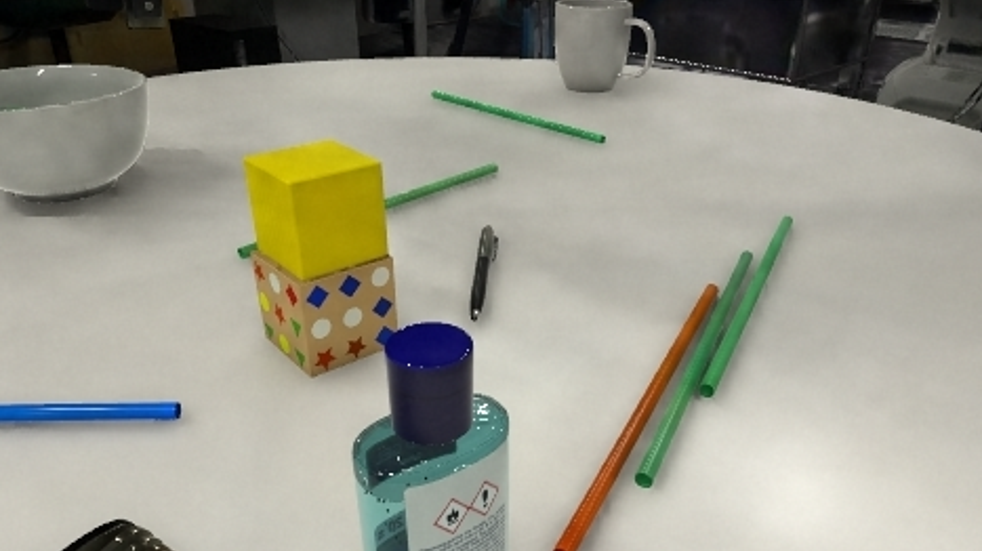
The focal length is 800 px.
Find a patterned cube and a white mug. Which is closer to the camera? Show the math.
Patterned cube: pixel (305, 320), depth ≈ 39.2 cm
White mug: pixel (591, 53), depth ≈ 91.4 cm
Depths: 39.2 < 91.4
Answer: patterned cube
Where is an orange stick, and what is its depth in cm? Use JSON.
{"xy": [566, 545], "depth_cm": 29.8}
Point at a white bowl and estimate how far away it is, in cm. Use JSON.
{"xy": [66, 127], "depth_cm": 56.2}
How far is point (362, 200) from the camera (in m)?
0.389
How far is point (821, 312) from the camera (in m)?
0.479
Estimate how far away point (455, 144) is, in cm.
76.6
